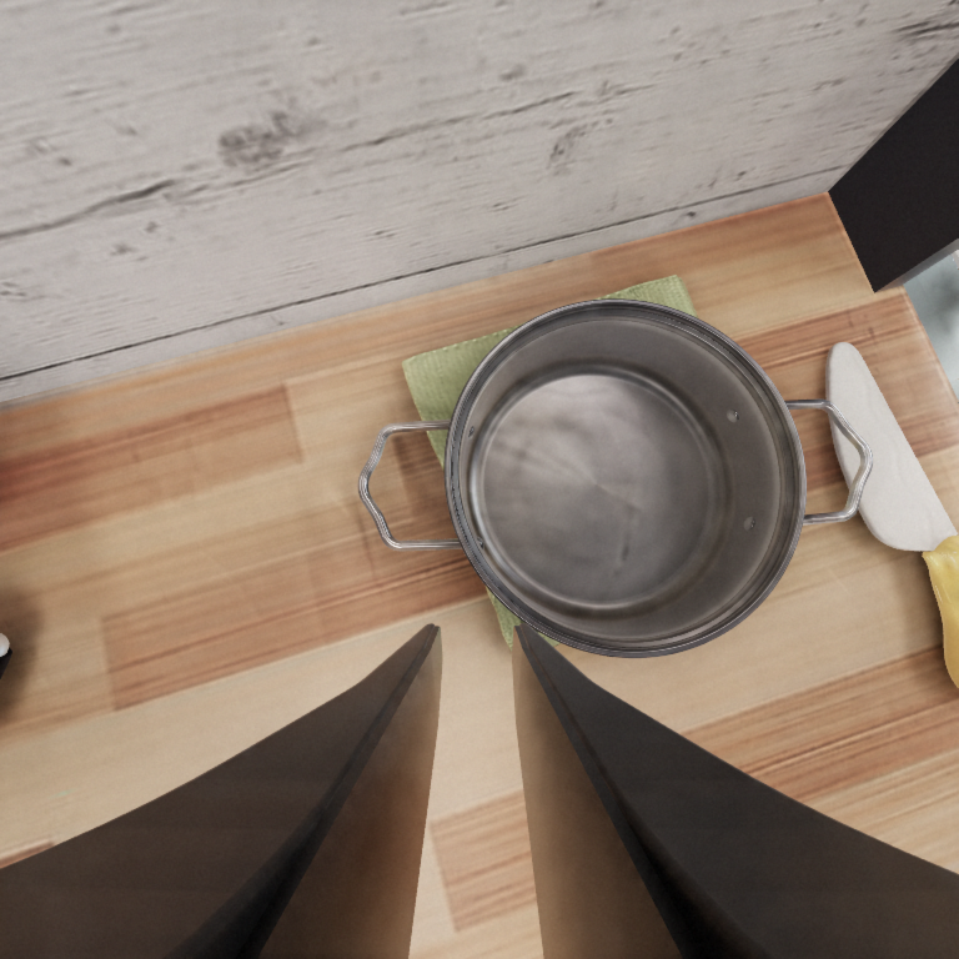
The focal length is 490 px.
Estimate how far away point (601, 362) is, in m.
0.167
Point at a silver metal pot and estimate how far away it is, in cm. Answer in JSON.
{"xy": [682, 462], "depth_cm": 16.4}
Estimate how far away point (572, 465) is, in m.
0.162
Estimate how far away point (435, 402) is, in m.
0.166
